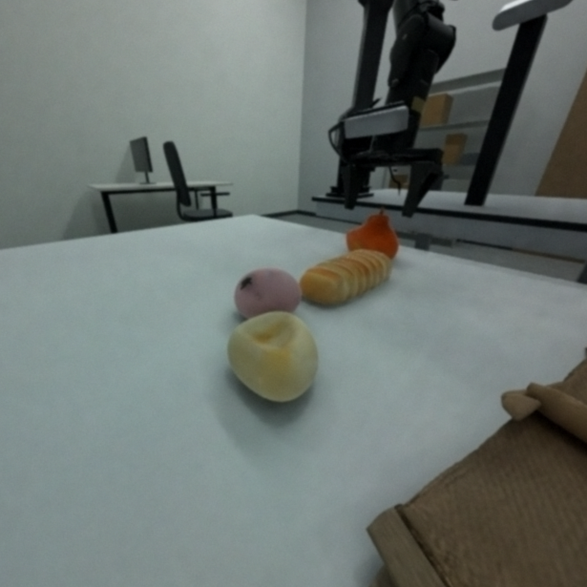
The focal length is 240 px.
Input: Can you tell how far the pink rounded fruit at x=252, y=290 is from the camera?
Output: 9.2 inches
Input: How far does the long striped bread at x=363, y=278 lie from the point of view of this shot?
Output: 11.9 inches
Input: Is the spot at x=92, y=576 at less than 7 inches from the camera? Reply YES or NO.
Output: YES
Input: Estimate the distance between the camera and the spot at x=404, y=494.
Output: 5.3 inches
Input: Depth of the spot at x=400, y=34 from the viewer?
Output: 13.0 inches
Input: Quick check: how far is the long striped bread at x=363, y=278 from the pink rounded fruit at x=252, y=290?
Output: 5.6 inches
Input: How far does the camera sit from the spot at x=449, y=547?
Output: 3.8 inches
